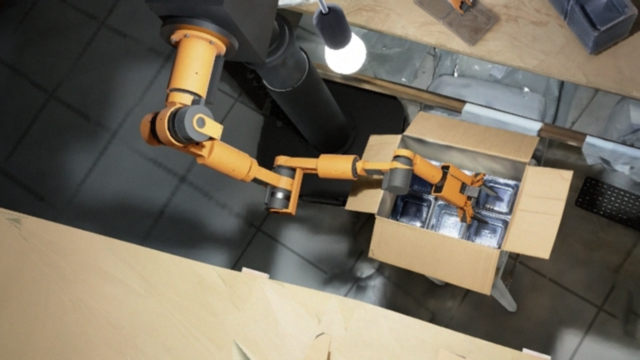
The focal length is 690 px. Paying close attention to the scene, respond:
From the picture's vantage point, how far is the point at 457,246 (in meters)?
1.730

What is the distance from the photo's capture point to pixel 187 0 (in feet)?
4.632

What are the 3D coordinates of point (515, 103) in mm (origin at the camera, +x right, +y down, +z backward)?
(757, -295, -2689)

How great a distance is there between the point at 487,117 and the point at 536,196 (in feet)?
1.300

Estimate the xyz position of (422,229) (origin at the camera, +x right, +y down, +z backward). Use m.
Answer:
(0.261, 0.126, -1.761)

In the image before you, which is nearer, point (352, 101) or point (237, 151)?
point (237, 151)

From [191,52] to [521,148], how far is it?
869 mm

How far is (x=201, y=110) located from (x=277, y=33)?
47.5cm

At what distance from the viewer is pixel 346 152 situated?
99.16 inches

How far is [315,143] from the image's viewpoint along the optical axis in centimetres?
242.8

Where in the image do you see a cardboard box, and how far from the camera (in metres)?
(473, 260), 1.717 metres

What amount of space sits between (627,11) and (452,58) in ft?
4.091

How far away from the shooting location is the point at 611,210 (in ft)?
8.584

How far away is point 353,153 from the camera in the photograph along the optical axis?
251.1cm

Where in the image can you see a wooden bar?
(610,151)

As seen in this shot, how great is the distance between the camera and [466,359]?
144.9cm

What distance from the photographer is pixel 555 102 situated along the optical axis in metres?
2.717

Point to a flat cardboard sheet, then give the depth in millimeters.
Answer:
[321, 340], 1519 millimeters

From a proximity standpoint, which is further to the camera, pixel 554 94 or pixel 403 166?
pixel 554 94

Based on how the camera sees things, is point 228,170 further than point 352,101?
No
